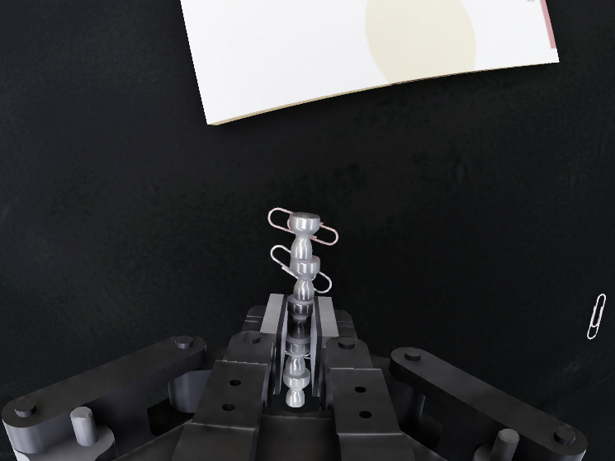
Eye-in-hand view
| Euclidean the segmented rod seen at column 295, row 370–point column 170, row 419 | 0.063 m |
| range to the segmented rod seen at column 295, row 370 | 0.156 m |
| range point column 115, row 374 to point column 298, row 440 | 0.047 m |
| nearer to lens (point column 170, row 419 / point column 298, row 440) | point column 298, row 440 |
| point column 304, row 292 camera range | 0.150 m |
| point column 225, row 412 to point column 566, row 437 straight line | 0.070 m |
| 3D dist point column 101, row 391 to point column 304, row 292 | 0.084 m |
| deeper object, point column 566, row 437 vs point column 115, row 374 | point column 115, row 374 |
